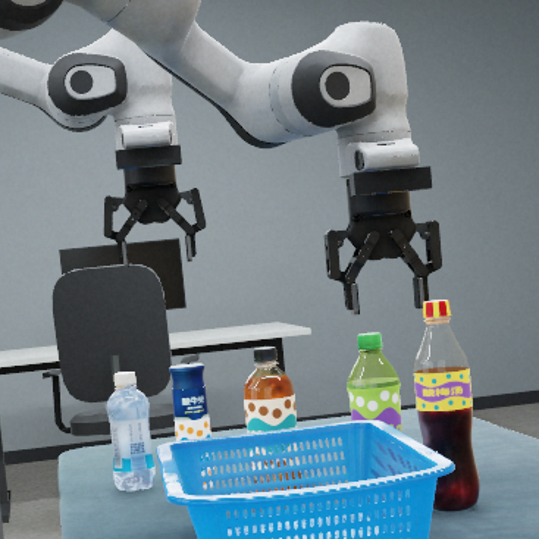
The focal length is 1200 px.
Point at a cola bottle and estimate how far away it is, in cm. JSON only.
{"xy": [436, 359], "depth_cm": 135.1}
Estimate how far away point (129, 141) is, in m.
1.639
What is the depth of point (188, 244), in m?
1.728
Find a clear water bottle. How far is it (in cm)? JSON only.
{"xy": [128, 435], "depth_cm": 168.0}
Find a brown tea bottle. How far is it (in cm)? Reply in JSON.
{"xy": [275, 392], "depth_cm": 150.6}
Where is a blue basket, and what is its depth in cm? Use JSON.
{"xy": [386, 460], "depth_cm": 131.0}
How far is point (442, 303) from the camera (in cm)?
135.9
